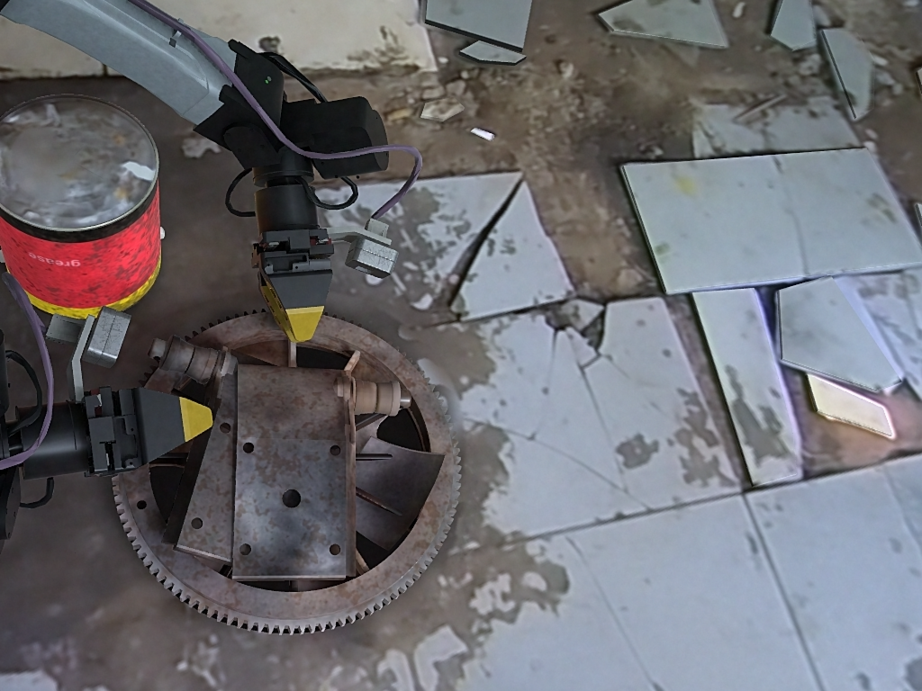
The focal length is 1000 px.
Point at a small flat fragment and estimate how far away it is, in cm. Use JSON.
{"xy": [437, 112], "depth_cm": 123.0}
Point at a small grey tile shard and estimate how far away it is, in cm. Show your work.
Position in the image: (493, 57)
Edges: (466, 47), (517, 63)
Span in the image = sqrt((517 - 466)^2 + (63 - 47)^2) = 53 px
Real span: about 6.9 cm
Depth = focal length * real span / span in the image = 1000 * 6.9 / 53 = 130.2 cm
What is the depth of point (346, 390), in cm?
94.6
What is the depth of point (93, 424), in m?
0.748
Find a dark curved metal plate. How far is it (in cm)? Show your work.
Position in the image: (406, 490)
Edges: (366, 537), (406, 448)
Span in the image = sqrt((406 - 366)^2 + (537 - 448)^2) = 98 px
Real span: about 9.4 cm
Depth = focal length * real span / span in the image = 1000 * 9.4 / 98 = 95.9 cm
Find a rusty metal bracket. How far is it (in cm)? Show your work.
Position in the image: (283, 419)
Edges: (293, 367), (293, 580)
Span in the image = 580 - 367 = 213 px
Real span: about 19.9 cm
Depth = focal length * real span / span in the image = 1000 * 19.9 / 213 = 93.4 cm
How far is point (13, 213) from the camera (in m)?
0.855
